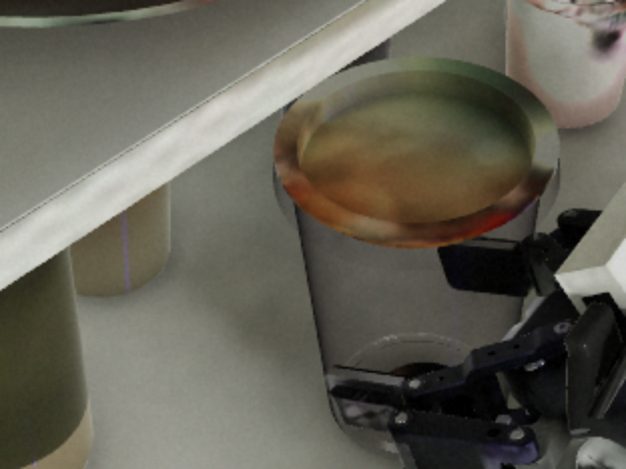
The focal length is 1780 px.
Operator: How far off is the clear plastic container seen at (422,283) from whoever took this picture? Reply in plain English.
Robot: It's about 62.5 centimetres away.
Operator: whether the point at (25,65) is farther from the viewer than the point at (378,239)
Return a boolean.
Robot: False
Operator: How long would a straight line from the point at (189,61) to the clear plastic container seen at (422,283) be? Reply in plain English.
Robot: Approximately 17.3 centimetres.
